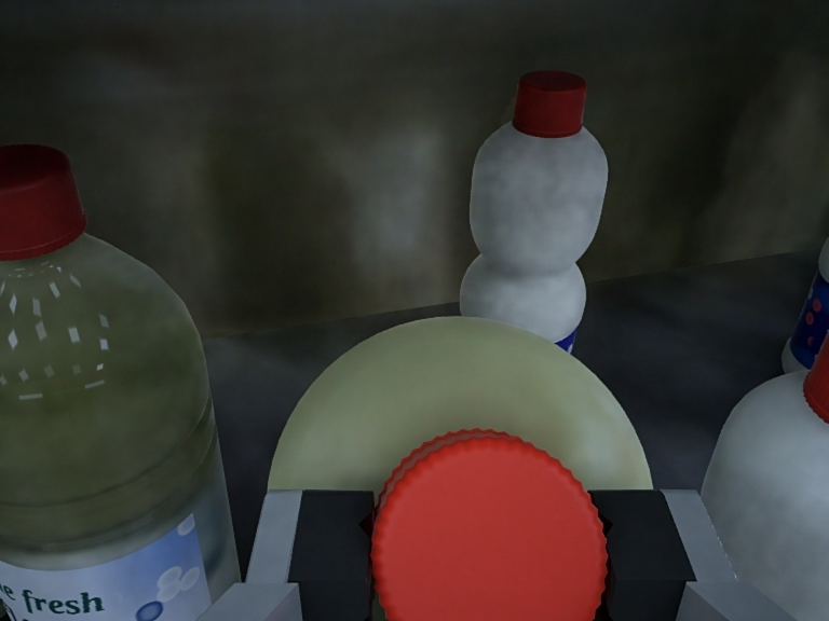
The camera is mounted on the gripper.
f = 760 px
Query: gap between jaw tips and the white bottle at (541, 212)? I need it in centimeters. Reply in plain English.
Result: Distance from the claw tips to the white bottle at (541, 212) is estimated at 25.8 centimeters.
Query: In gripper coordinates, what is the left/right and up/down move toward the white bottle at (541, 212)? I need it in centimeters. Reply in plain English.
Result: The sideways and vertical offset from the gripper's axis to the white bottle at (541, 212) is 4.9 centimeters to the right and 6.3 centimeters down.
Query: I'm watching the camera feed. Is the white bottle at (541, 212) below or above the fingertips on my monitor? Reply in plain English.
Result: The white bottle at (541, 212) appears above the fingertips in the photo.
